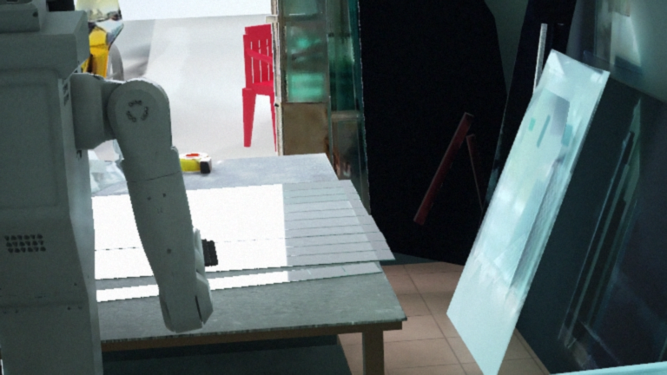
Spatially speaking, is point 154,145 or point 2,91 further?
point 154,145

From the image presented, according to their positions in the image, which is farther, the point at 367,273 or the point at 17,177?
the point at 367,273

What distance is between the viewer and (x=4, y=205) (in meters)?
2.345

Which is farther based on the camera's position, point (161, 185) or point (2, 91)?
point (161, 185)

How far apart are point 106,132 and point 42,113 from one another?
0.785 ft

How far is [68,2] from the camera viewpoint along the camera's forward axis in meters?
2.628

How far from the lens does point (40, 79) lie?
7.524 ft

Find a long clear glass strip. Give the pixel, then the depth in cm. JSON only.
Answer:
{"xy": [332, 259], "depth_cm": 377.2}

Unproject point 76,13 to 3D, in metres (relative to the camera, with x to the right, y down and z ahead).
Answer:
(-0.486, -0.329, 2.411)

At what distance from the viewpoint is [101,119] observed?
8.216 feet

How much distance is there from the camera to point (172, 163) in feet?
8.371

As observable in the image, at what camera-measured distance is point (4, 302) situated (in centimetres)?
255.1

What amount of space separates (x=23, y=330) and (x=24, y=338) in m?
0.017

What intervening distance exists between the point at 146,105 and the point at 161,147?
87 mm

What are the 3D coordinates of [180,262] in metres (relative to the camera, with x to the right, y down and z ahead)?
(-0.310, 0.152, 2.576)

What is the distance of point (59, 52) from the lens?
2.295 m

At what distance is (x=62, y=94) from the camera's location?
2.362 meters

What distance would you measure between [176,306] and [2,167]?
0.492 meters
